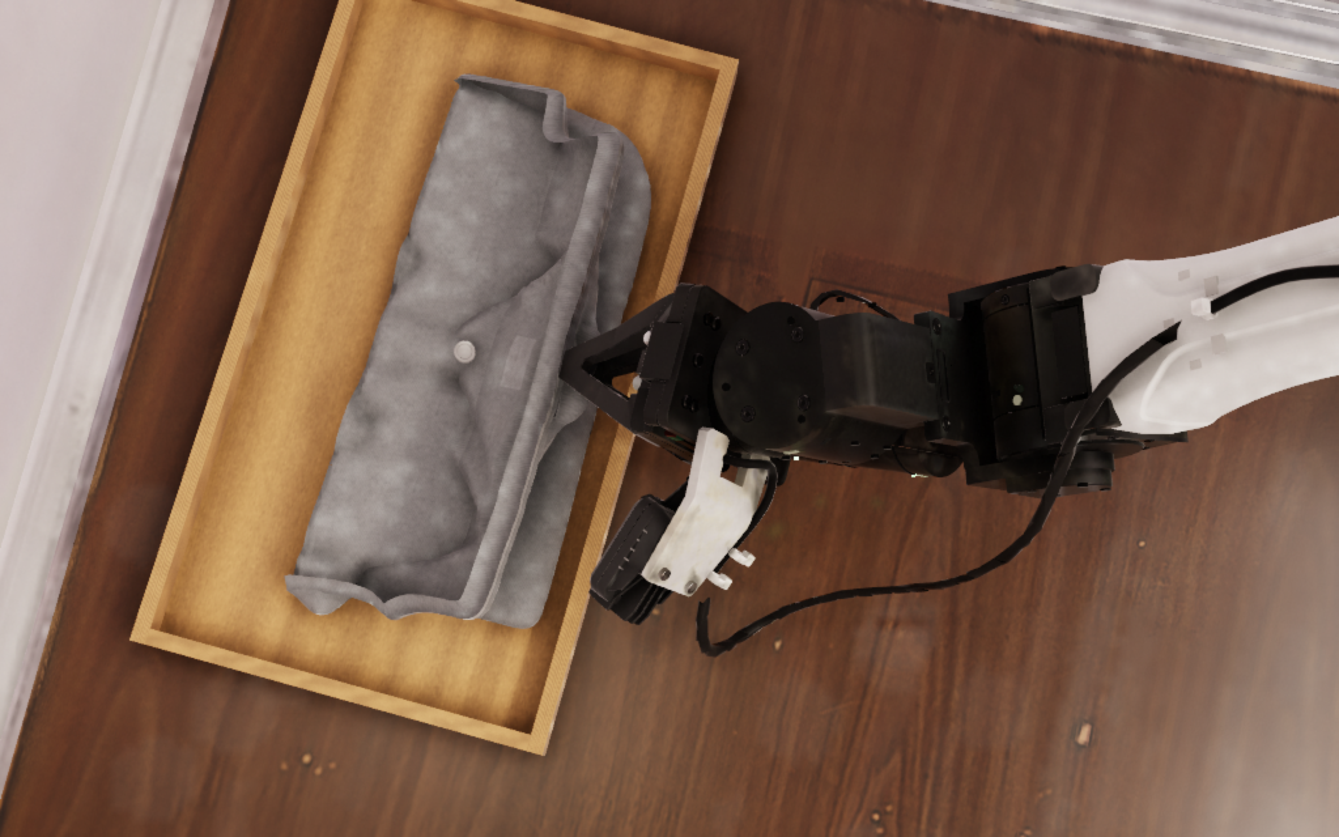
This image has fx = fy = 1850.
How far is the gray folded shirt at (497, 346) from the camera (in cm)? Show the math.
Physical span ~ 27.2 cm
Endpoints: (406, 615), (578, 112)
Apparent span = sqrt((578 - 406)**2 + (615 - 112)**2) = 532 px
Depth = focal length * physical span / apparent span = 1850 * 27.2 / 532 = 94.6 cm
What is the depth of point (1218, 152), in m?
0.98
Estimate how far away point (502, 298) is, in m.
0.94
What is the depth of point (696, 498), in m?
0.80
